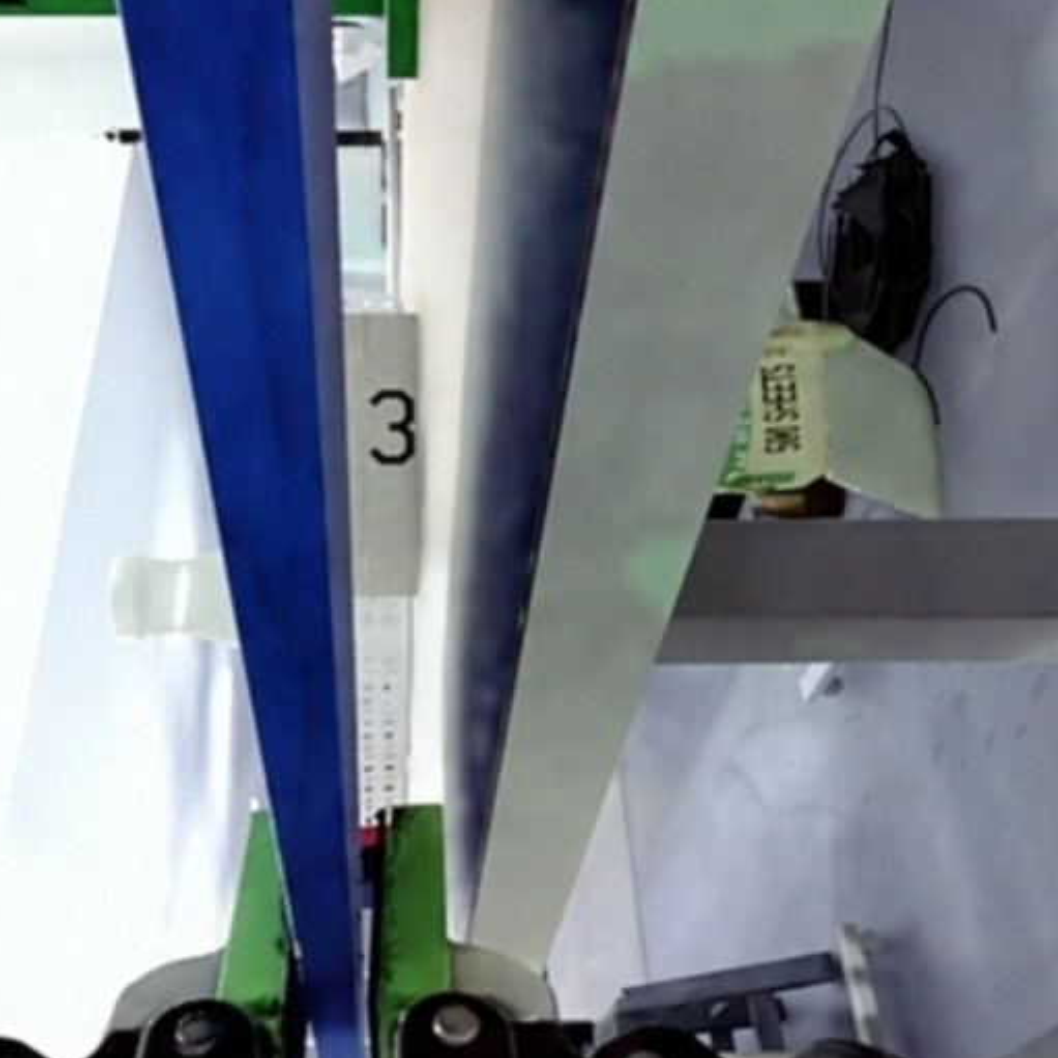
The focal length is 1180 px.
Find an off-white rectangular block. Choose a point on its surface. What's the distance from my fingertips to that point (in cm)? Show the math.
Where the fingertips would meet: pixel (339, 873), depth ≈ 16.4 cm
Off-white rectangular block: pixel (394, 361), depth ≈ 46.9 cm
Ahead = object depth - fingertip depth = 46.9 - 16.4 = 30.5 cm
Right of the fingertips ≈ 0.7 cm
Down from the fingertips ≈ -12.6 cm
Distance = √(ahead² + right² + down²) = √(30.5² + 0.7² + (-12.6)²) = 33.0 cm
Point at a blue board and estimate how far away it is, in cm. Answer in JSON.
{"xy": [243, 307], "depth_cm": 5.1}
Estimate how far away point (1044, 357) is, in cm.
162.4
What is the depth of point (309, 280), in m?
0.050
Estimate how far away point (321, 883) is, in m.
0.107
